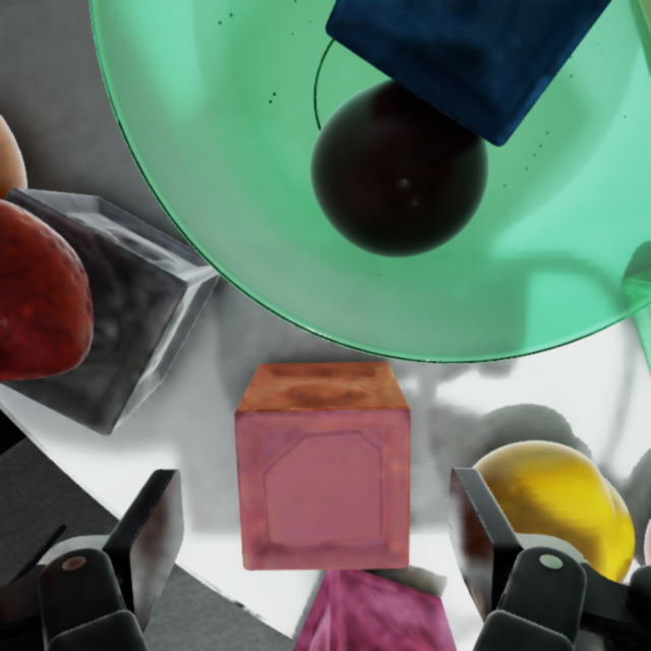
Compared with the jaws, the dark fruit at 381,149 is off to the right.
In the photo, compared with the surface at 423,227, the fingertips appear lower.
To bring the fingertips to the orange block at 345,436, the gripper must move 0.008 m right, 0.011 m up and 0.009 m forward.
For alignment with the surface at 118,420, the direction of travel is left.
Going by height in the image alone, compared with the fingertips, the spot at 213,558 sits lower.
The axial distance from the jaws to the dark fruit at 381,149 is 0.005 m.
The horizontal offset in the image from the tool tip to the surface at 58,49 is 0.093 m left.
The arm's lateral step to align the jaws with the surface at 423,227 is 0.030 m right.
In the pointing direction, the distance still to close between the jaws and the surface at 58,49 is 0.059 m.
